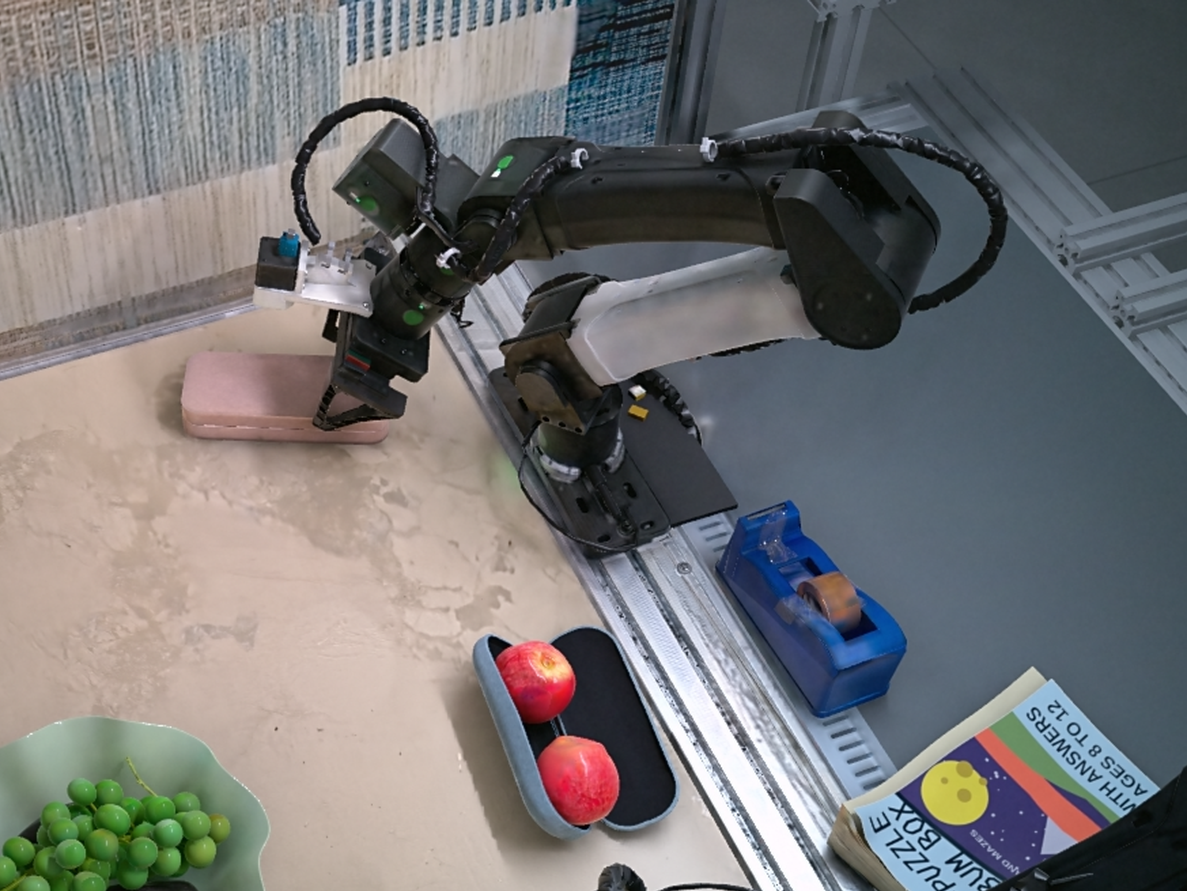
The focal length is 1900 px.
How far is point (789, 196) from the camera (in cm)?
115.7
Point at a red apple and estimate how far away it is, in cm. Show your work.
Pixel: (539, 665)
Opposite edges: (522, 643), (556, 715)
Apparent size = √((556 − 522)² + (715 − 643)²) = 80 px
Real size ≈ 5.4 cm
Distance from the camera = focal length × real size / apparent size = 1900 × 5.4 / 80 = 128.2 cm
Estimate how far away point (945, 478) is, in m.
1.480
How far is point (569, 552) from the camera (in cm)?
144.4
